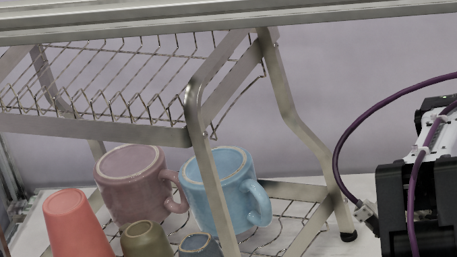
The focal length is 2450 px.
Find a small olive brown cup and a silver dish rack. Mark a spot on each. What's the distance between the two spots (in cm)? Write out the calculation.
Small olive brown cup: at (152, 248), depth ≈ 330.8 cm
Silver dish rack: at (193, 133), depth ≈ 299.4 cm
Difference across the image ≈ 15.3 cm
Depth difference = 330.8 − 299.4 = 31.4 cm
Distance = √(difference across the image² + depth difference²) = √(15.3² + 31.4²) = 34.9 cm
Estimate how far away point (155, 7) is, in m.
2.094
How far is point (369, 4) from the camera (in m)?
2.032
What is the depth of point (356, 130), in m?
3.476
